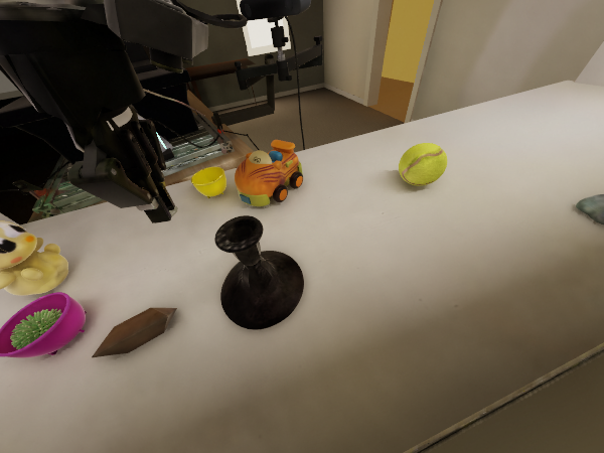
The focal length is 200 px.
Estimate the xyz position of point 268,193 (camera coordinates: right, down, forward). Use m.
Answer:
(-0.053, -0.051, 0.311)

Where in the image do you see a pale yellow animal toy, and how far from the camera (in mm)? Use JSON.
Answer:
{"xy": [8, 244], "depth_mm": 210}

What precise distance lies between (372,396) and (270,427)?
81 millimetres

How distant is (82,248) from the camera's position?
0.307 m

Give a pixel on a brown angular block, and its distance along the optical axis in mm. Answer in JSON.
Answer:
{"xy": [125, 343], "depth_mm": 188}

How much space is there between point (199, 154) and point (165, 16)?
1.857ft

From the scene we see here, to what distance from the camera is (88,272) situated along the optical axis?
0.273m

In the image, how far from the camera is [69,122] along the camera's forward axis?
0.144m

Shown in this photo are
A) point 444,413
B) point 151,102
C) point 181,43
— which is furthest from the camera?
point 151,102

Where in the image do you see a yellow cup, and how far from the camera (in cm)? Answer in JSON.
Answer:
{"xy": [211, 185], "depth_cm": 33.7}

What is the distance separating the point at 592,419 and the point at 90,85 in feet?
1.025

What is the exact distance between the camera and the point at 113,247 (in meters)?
0.302

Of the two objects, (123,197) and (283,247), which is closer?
(123,197)

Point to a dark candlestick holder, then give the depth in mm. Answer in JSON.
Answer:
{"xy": [258, 302], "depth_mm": 206}

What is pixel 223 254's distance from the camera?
0.889ft

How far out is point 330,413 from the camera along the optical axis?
0.155 meters

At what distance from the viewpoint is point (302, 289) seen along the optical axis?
222 millimetres

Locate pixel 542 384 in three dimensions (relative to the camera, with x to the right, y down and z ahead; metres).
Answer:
(0.165, 0.108, 0.145)

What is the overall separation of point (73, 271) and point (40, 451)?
20.2 centimetres

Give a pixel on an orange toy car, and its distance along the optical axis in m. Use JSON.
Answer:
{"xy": [252, 175], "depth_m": 0.301}

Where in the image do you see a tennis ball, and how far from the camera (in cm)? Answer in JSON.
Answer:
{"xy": [416, 164], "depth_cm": 29.0}

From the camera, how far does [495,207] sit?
10.98 inches

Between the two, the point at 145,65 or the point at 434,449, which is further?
the point at 145,65
